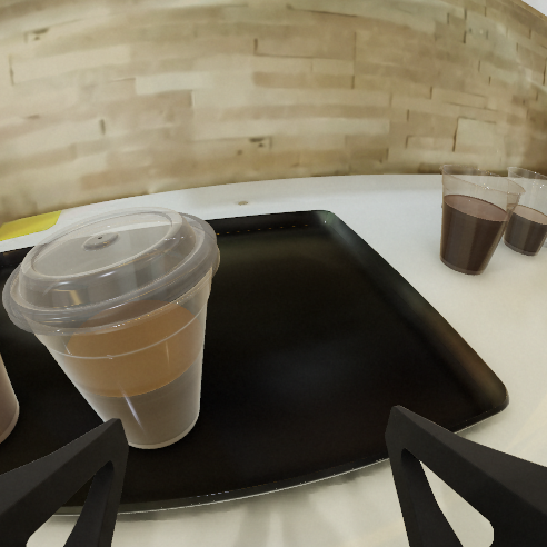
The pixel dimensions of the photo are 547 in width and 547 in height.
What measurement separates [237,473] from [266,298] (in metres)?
0.153

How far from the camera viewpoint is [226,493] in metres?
0.130

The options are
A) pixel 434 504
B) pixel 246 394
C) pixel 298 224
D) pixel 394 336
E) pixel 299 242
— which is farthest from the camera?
pixel 298 224

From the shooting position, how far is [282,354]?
0.232 m

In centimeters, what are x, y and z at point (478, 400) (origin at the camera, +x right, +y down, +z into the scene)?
(13.1, 7.8, 19.2)

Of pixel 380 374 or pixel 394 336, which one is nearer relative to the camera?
pixel 380 374

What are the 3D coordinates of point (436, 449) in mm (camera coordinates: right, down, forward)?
(41, 43, 76)

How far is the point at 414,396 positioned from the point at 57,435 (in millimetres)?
213

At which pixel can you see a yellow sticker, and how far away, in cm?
(38, 225), 44.5 cm

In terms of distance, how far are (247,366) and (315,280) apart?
11.7 centimetres

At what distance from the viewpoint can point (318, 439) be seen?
0.572 feet

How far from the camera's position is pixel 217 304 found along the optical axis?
0.917 ft

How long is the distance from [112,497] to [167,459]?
0.255 feet

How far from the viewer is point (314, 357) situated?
0.229m

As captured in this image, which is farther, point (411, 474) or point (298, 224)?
point (298, 224)

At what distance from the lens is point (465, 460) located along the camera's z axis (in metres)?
0.063

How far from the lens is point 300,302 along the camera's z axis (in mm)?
283

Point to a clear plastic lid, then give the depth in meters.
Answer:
(118,268), 0.107 meters

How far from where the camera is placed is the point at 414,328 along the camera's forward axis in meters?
0.256
